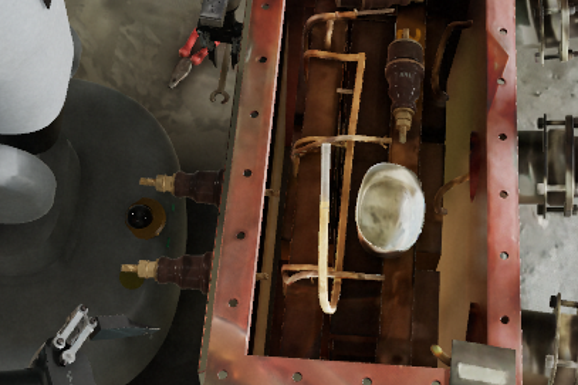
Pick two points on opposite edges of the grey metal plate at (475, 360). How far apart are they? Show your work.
Actual size ≈ 7.4 cm
Edges: (450, 367), (515, 375)
Size in the image = √((515 - 450)² + (375 - 367)²) = 65 px
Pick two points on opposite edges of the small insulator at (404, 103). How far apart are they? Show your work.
Actual size ≈ 11.4 cm
Edges: (404, 58), (404, 141)
Size in the image = 141 - 58 = 83 px
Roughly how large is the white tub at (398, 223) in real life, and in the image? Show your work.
Actual size ≈ 12.4 cm
Edges: (390, 163), (390, 258)
Size in the image = 258 - 163 = 95 px
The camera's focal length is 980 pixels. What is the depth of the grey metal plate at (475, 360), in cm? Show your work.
Distance = focal length × actual size / size in the image = 980 × 7.4 / 65 = 111.6 cm
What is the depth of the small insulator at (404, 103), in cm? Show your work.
Distance = focal length × actual size / size in the image = 980 × 11.4 / 83 = 134.6 cm
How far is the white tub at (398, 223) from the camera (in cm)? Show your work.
Distance = focal length × actual size / size in the image = 980 × 12.4 / 95 = 127.9 cm
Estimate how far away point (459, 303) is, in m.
1.326
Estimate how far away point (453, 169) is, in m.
1.485
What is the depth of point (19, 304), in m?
1.468
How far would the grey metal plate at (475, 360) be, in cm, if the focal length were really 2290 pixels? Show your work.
Distance = focal length × actual size / size in the image = 2290 × 7.4 / 65 = 260.7 cm
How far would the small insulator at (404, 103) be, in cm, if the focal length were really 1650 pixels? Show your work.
Distance = focal length × actual size / size in the image = 1650 × 11.4 / 83 = 226.6 cm
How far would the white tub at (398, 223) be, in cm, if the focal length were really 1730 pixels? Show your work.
Distance = focal length × actual size / size in the image = 1730 × 12.4 / 95 = 225.8 cm
